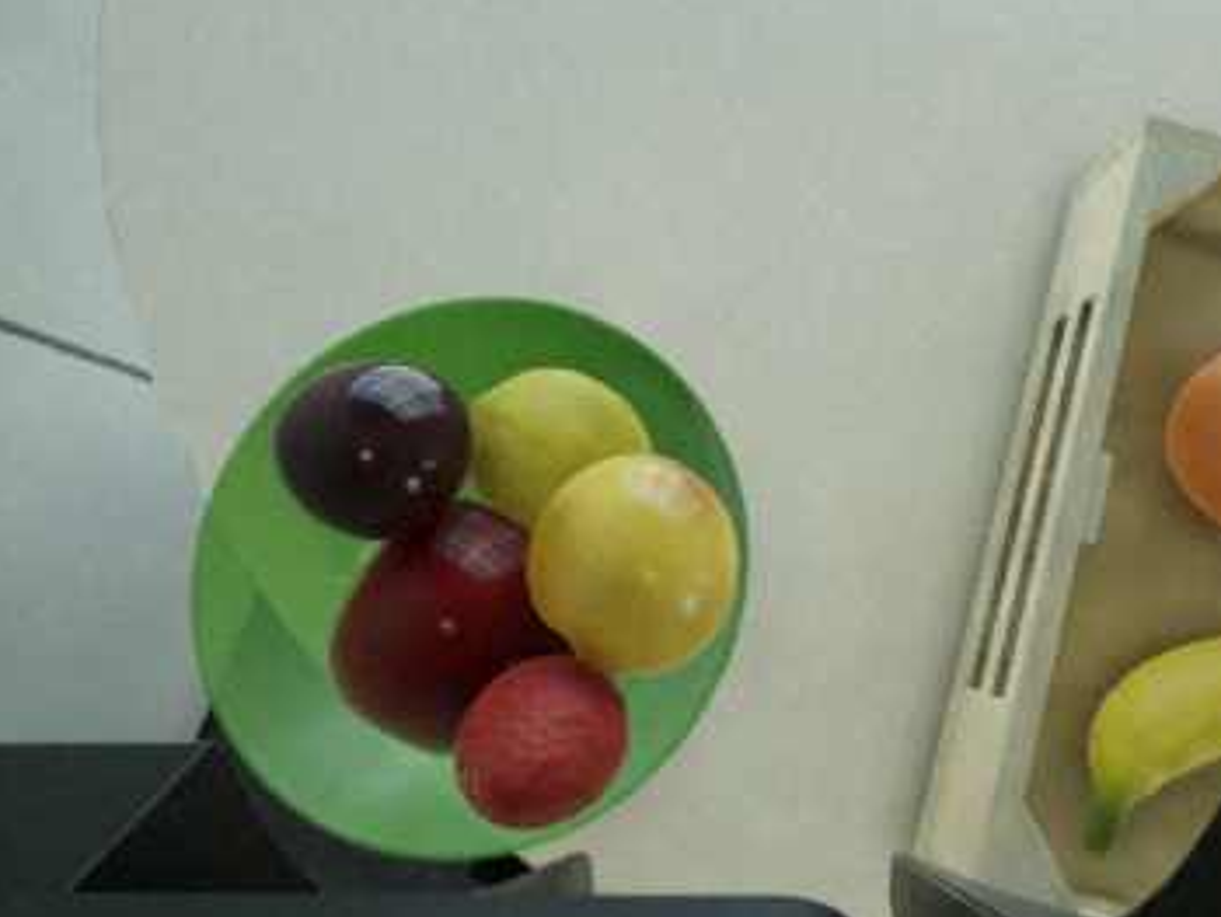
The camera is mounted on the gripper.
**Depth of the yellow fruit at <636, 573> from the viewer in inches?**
7.5 inches

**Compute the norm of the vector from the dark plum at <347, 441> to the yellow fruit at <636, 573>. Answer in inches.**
3.2 inches

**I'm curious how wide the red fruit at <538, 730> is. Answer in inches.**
1.6 inches

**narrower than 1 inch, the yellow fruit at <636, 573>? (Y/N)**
N

